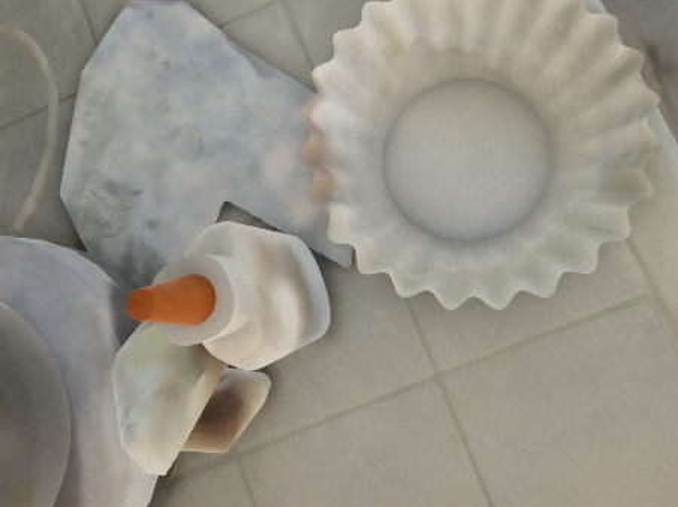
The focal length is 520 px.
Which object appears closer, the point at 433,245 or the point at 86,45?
the point at 433,245

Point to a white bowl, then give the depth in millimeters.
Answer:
[457,151], 265 millimeters

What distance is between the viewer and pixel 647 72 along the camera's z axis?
109.4 centimetres

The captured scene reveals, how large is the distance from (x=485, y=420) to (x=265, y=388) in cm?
10.9

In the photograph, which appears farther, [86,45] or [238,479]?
[86,45]

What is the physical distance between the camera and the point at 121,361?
8.02 inches

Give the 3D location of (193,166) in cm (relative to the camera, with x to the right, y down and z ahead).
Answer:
(-7.8, -4.8, 28.7)

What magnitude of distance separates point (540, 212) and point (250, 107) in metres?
0.159

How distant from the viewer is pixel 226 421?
23.1 cm

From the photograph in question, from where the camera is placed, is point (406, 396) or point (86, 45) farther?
point (86, 45)

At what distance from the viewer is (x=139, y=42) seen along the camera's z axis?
11.38 inches

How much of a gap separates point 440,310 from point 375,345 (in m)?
0.037

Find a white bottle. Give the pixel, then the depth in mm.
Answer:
(246, 319), 174 mm

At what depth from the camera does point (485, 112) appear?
263 millimetres

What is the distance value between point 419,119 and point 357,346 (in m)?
0.122

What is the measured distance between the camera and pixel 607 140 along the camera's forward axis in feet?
0.710

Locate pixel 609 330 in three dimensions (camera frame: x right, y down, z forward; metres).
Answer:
(0.131, 0.037, 0.249)

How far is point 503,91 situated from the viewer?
262 mm

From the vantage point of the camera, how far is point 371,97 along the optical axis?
0.822ft
